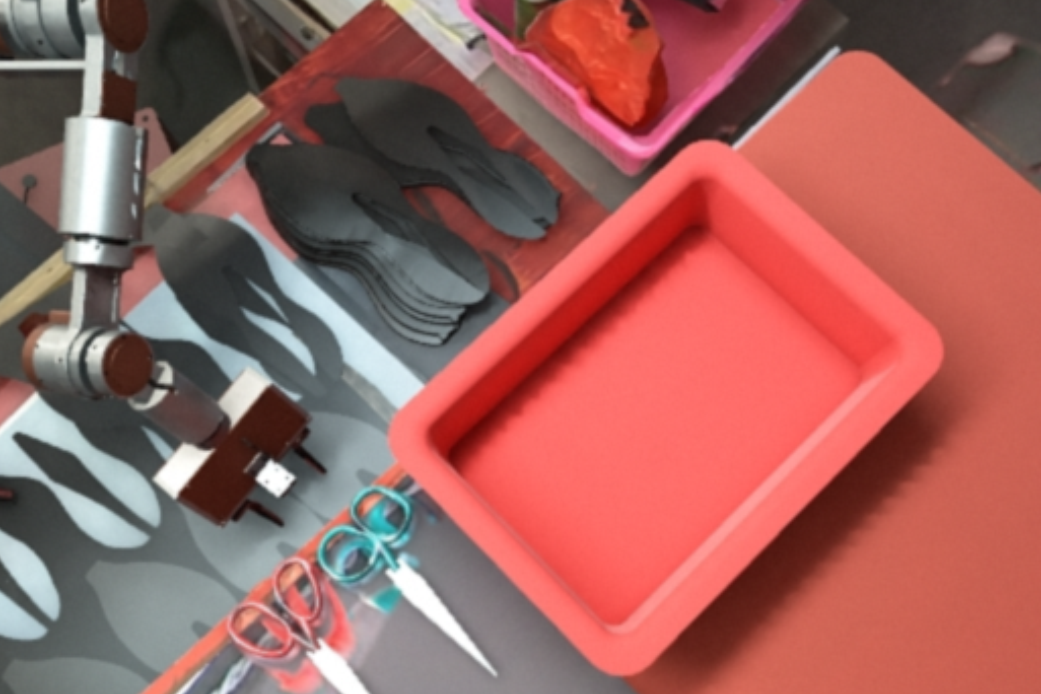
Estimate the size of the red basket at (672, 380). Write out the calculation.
True size ≈ 36.5 cm
Opposite edges: (497, 564), (827, 233)
Size in the image = √((827 - 497)² + (564 - 233)²) = 467 px
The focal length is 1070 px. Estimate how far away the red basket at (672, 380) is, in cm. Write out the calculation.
Distance = focal length · true size / size in the image = 1070 · 36.5 / 467 = 83.6 cm
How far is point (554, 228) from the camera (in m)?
1.367
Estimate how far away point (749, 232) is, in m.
0.888
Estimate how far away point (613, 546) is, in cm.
87.9
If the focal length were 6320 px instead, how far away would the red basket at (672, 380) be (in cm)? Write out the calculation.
Distance = focal length · true size / size in the image = 6320 · 36.5 / 467 = 494.0 cm
